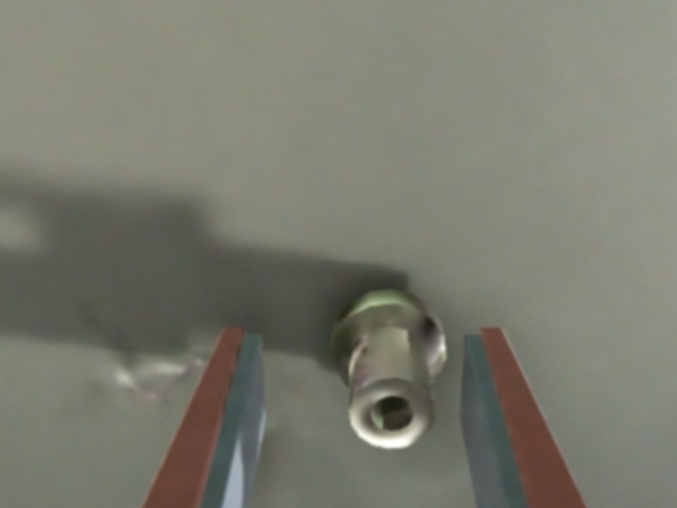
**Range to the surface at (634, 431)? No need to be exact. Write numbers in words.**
Eighteen centimetres.

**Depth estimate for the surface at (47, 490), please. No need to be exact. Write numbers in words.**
Nineteen centimetres.

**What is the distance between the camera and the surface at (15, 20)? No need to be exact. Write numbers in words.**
Fifteen centimetres.

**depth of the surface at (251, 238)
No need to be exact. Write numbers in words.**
Sixteen centimetres.

